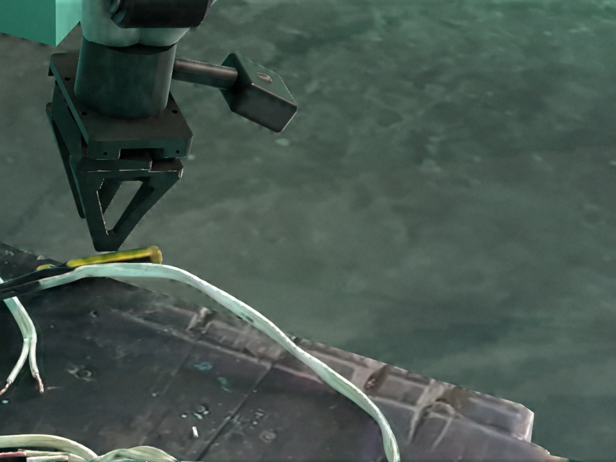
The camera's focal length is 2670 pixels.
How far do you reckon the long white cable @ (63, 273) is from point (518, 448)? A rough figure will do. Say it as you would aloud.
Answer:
Thirty centimetres
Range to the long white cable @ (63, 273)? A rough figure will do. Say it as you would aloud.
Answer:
One hundred sixty-four centimetres
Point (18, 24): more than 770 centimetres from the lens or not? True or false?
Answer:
False
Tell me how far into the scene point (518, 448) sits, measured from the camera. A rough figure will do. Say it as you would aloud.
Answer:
One hundred fifty-eight centimetres
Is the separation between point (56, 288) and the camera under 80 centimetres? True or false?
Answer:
False
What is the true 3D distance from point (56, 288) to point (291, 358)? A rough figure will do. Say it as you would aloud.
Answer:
Sixteen centimetres
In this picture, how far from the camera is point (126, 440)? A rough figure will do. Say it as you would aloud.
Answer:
One hundred fifty-seven centimetres
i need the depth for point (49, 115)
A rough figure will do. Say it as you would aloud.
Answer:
One hundred sixty-four centimetres
